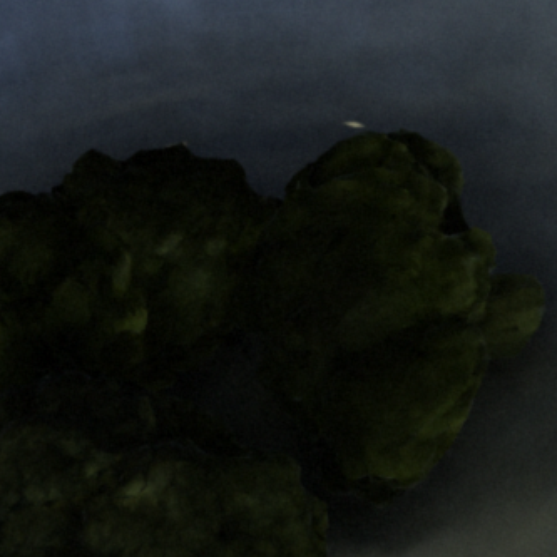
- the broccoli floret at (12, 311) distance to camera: 38 centimeters
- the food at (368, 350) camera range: 35 centimeters
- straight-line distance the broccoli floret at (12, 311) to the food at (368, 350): 6 centimeters
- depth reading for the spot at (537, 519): 37 centimeters
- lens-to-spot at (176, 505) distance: 33 centimeters
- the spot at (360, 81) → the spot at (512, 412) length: 8 centimeters
